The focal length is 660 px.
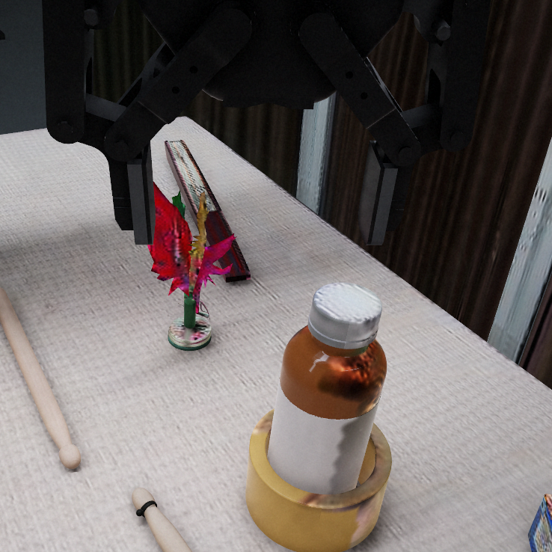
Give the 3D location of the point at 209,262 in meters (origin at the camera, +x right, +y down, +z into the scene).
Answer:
(-0.056, -0.011, 0.558)

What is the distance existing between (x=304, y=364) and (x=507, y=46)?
0.50 meters

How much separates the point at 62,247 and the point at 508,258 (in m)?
0.50

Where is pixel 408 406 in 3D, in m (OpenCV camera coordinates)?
(0.112, 0.110, 0.551)

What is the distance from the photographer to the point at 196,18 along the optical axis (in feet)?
0.68

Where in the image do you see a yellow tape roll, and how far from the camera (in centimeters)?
[339,513], 40.5 centimeters

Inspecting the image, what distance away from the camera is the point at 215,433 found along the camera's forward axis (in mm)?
509

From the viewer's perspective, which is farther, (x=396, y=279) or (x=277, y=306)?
(x=396, y=279)

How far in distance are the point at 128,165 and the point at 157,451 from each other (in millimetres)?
307

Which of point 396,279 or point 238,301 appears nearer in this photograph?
point 238,301

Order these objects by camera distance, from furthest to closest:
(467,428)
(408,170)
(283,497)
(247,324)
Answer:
(247,324) → (467,428) → (283,497) → (408,170)

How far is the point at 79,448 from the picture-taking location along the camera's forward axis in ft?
1.60

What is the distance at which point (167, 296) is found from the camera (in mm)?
659

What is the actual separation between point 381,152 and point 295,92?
0.04 m

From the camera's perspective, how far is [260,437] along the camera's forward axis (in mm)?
445

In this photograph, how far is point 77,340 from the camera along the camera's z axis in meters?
0.59

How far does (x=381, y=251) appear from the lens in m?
1.00

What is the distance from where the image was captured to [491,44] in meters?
0.73
